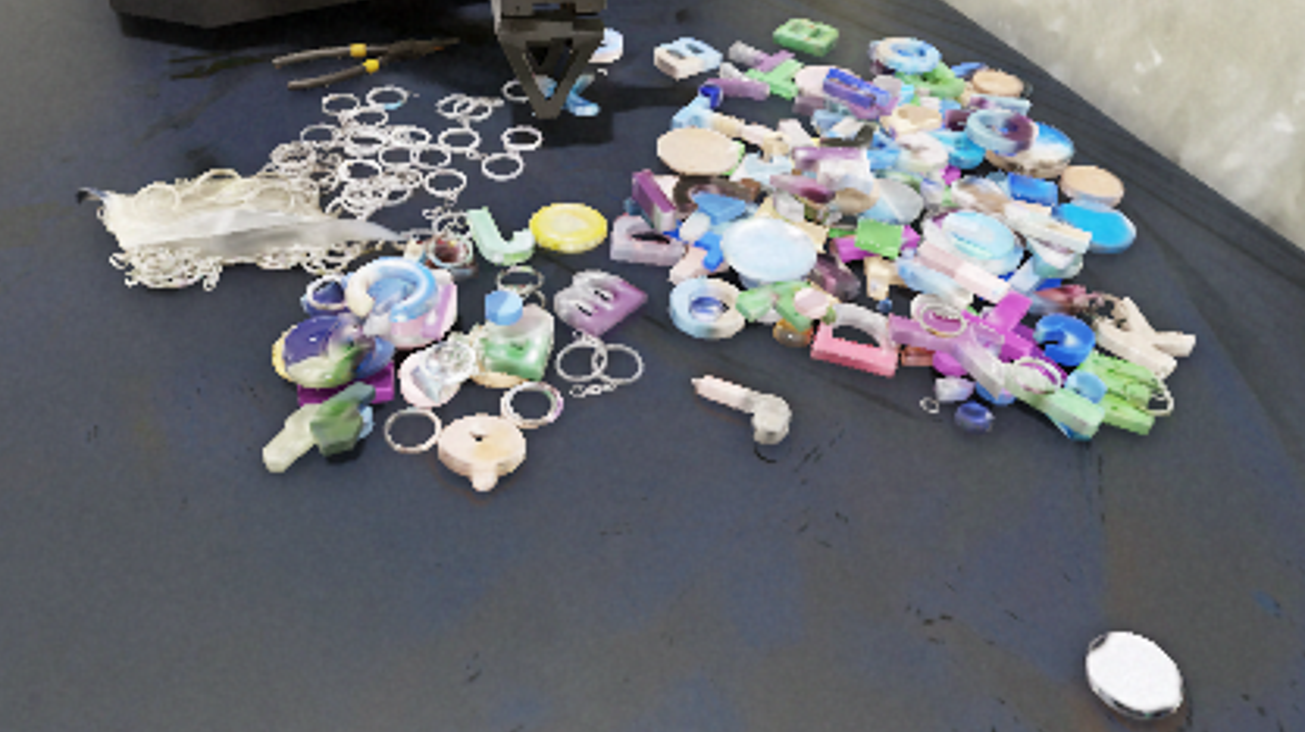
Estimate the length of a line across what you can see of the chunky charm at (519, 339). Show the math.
Real size ≈ 4.3 cm
Opposite edges: (472, 330), (550, 345)
Apparent size = √((550 − 472)² + (345 − 330)²) = 79 px
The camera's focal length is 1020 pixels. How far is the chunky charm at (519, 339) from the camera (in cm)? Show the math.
Distance from the camera = focal length × real size ÷ apparent size = 1020 × 4.3 ÷ 79 = 55.5 cm
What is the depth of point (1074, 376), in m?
0.533
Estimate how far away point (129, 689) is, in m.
0.398
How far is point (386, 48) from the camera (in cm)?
81.2
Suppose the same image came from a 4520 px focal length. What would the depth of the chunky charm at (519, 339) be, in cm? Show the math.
Distance from the camera = focal length × real size ÷ apparent size = 4520 × 4.3 ÷ 79 = 246.0 cm
